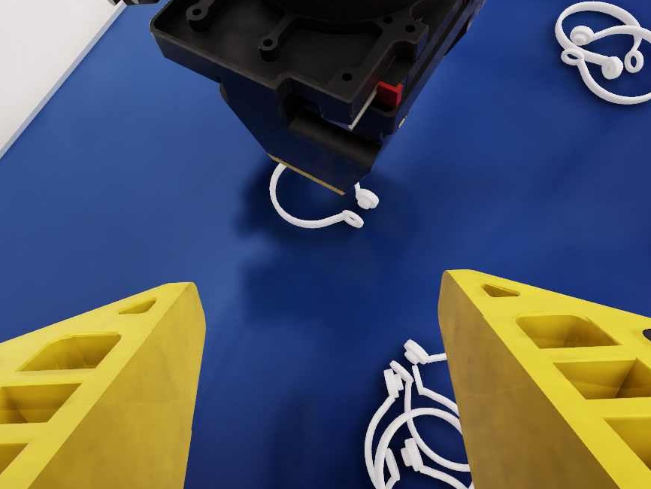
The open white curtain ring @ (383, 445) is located 4.4 inches from the end effector's fingertips.
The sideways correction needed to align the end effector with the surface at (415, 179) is 2.0 inches right.
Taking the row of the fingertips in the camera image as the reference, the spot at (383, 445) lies below it.
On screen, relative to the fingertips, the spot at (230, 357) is lower.
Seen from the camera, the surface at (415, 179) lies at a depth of 9.7 inches.
